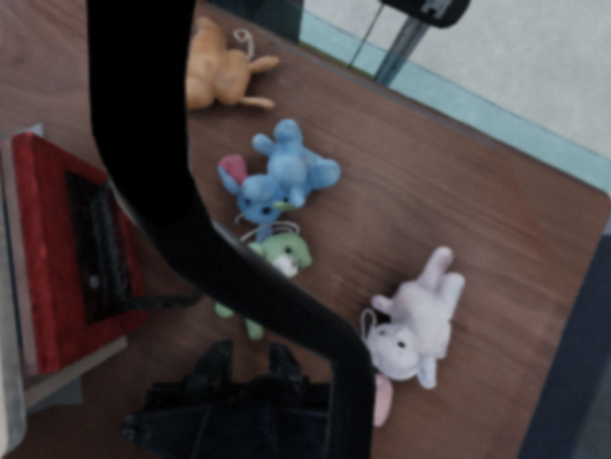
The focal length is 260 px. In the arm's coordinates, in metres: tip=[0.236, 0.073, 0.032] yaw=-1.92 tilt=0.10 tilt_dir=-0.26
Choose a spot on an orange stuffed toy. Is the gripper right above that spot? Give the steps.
Orange stuffed toy: pixel (229, 70)
Where the gripper would land: (253, 346)
Offset right in the image ≈ -0.015 m
Offset up in the image ≈ 0.203 m
Image right, in the arm's axes = (cos(yaw), sin(yaw)) = (cos(-1.92), sin(-1.92)) = (-0.342, -0.940)
Image up, in the arm's axes = (-sin(yaw), cos(yaw)) = (0.940, -0.342)
Move = offset right · image right + offset up · image up = -0.015 · (-0.342, -0.940) + 0.203 · (0.940, -0.342) = (0.196, -0.055) m
Goal = tip + move = (0.236, 0.073) + (0.196, -0.055) = (0.432, 0.018) m
Length of the move = √(0.196² + (-0.055)²) = 0.204 m
Lined up (within 0.02 m)? 0.204 ≥ 0.02, so no
